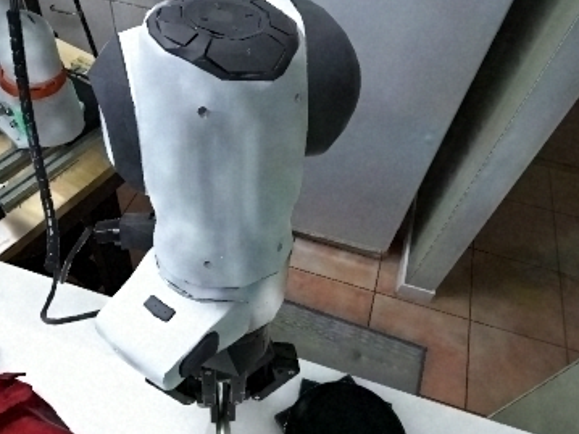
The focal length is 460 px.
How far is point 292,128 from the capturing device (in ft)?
0.712

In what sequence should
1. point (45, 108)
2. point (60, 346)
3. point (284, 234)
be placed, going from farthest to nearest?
point (45, 108) > point (60, 346) > point (284, 234)

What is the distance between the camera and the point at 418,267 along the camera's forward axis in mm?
1649

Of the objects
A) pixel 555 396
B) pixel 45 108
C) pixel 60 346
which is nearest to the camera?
pixel 60 346

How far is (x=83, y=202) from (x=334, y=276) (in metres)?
1.043

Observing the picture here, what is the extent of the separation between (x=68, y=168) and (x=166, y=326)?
0.862 meters

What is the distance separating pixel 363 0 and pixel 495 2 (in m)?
0.295

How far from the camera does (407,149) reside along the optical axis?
1.483 meters

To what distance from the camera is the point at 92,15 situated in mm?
1645

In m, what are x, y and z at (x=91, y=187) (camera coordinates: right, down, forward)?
(-0.439, -0.061, 0.976)

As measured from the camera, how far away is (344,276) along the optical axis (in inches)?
69.80

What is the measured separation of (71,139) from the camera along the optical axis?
3.197ft

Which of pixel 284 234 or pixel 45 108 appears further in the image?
pixel 45 108

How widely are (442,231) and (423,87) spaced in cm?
44.5

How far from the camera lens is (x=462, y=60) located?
1.266 metres

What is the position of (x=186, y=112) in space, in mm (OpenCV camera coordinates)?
(-45, -43, 196)

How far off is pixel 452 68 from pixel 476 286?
89.8cm

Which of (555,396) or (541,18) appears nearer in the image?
(555,396)

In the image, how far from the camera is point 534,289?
6.087 ft

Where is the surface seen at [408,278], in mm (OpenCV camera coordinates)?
(432, 237, 1735)

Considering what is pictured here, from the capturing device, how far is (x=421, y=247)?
5.550 feet

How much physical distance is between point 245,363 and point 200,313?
3.34 inches
